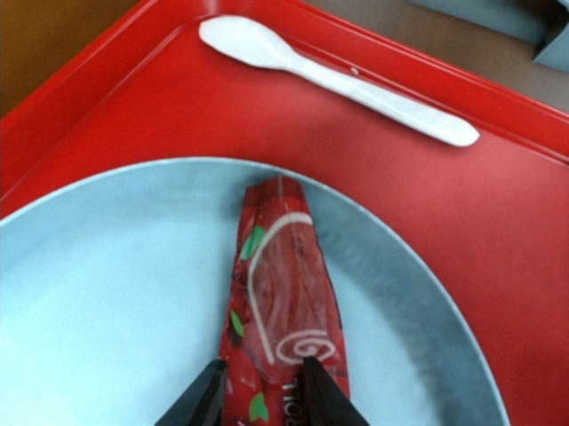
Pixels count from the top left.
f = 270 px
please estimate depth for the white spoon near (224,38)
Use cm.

Maybe 13.8 cm.

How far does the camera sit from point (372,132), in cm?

It's roughly 14.0 cm from the lens.

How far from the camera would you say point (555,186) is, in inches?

Depth: 5.4 in.

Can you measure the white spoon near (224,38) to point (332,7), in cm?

Roughly 9.0 cm.

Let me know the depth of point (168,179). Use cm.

It's 10.3 cm away.

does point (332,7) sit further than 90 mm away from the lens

Yes

